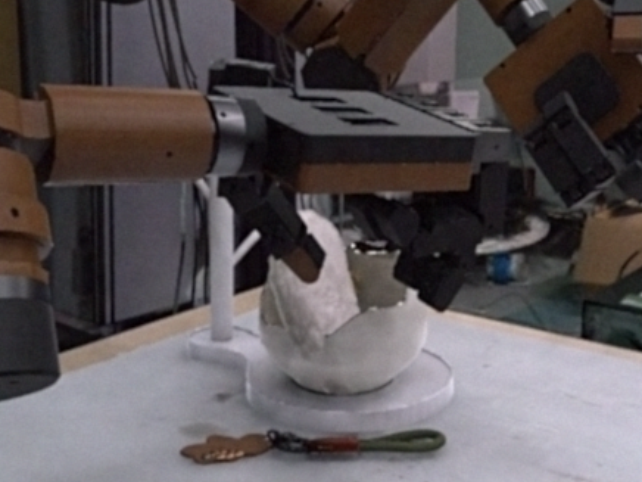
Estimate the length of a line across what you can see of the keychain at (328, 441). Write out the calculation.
Real size ~ 18.7 cm
Endpoints: (179, 450), (444, 435)
Size in pixels = sqrt((444 - 179)**2 + (450 - 435)**2) = 265 px
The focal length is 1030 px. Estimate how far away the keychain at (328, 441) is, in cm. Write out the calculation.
Distance from the camera = focal length * real size / size in pixels = 1030 * 18.7 / 265 = 72.7 cm
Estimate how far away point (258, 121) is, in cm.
57.5
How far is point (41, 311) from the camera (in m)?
0.473
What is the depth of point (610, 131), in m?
0.902
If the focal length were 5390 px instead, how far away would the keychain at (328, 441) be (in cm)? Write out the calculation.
Distance from the camera = focal length * real size / size in pixels = 5390 * 18.7 / 265 = 380.4 cm
